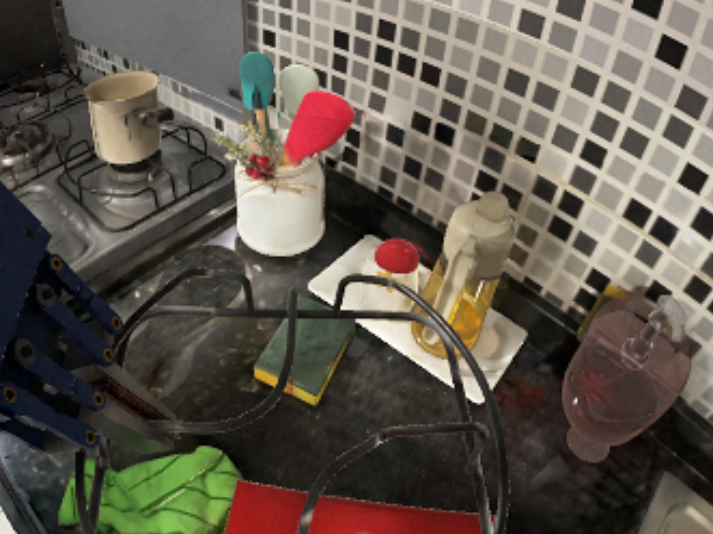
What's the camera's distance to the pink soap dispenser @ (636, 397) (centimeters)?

41.5 centimeters

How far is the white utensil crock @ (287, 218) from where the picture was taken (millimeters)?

602 millimeters

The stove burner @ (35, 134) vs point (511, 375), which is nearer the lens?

point (511, 375)

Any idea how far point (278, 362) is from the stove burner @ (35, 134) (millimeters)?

661 millimeters

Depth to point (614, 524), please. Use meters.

0.437 meters

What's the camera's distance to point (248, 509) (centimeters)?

33.9 centimeters

